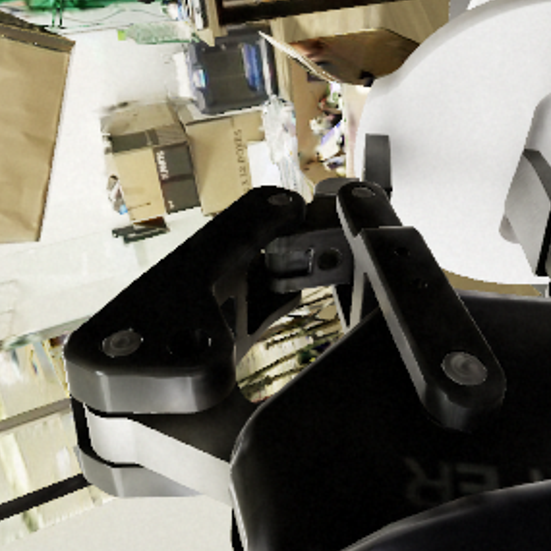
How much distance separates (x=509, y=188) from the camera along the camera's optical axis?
159 millimetres

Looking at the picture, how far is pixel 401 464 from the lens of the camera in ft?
0.231

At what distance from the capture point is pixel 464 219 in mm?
174

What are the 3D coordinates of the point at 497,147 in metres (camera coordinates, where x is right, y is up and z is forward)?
(0.065, 0.037, 0.150)

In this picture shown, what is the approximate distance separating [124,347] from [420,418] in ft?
0.138

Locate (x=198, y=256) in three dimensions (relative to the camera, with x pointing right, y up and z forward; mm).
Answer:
(-13, 4, 102)

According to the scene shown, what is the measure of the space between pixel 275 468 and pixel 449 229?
128 mm

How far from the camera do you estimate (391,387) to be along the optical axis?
8.0 centimetres

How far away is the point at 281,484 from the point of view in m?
0.070

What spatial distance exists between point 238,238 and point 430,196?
0.284ft

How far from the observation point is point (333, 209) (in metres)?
0.126

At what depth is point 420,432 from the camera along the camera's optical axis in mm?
74

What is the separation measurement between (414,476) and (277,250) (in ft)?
0.199

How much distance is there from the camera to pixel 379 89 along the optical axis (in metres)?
0.151

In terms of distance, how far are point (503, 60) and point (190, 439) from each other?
11.5cm

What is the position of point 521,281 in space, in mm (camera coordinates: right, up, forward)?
(90, -2, 194)

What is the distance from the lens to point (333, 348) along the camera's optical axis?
0.289ft
